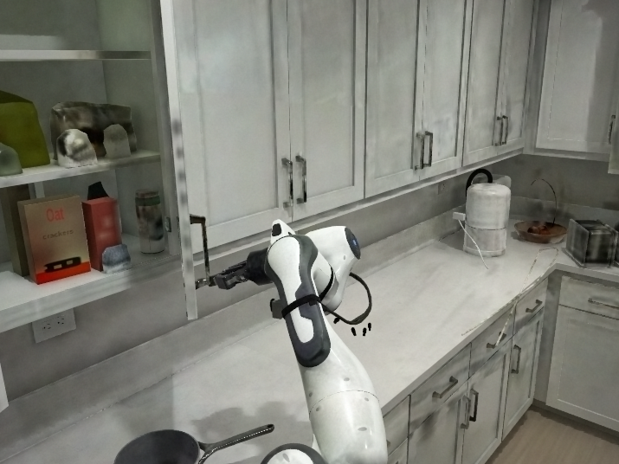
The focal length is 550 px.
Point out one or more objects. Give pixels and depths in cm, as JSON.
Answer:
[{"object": "cabinet door", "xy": [185, 227], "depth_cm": 100.6}, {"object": "pot", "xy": [167, 462], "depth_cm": 142.2}]

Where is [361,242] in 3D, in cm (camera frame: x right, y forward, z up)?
(24.8, 260.6, -5.2)

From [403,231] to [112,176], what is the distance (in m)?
1.697

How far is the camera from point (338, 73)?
5.764 ft

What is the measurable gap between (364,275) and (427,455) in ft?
2.874

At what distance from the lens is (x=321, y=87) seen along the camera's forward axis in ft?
5.596

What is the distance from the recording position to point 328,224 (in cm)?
238.3

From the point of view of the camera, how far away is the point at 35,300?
1151 mm

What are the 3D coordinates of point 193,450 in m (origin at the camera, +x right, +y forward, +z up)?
(-0.292, 1.379, -0.551)

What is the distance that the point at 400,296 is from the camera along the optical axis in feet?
8.021

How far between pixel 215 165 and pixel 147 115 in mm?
210

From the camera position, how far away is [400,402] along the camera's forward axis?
180.8 centimetres

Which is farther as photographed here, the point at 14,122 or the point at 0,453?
the point at 0,453

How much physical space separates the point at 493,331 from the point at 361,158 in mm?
1022

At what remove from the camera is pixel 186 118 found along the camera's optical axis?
133.2cm

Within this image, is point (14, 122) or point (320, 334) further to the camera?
point (14, 122)

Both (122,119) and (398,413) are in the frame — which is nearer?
(122,119)

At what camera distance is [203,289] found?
75.00 inches
